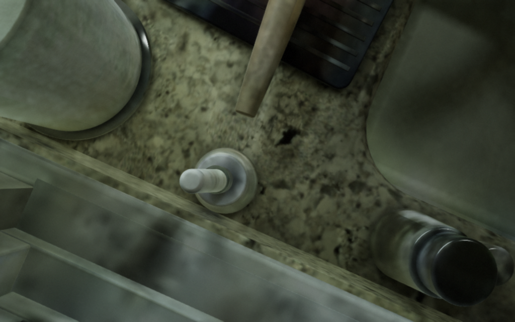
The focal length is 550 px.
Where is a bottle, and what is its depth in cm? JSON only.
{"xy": [397, 236], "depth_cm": 52.1}
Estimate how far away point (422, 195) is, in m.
0.843
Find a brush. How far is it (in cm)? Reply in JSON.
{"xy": [226, 187], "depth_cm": 50.5}
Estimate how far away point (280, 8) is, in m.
0.574
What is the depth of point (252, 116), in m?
0.584
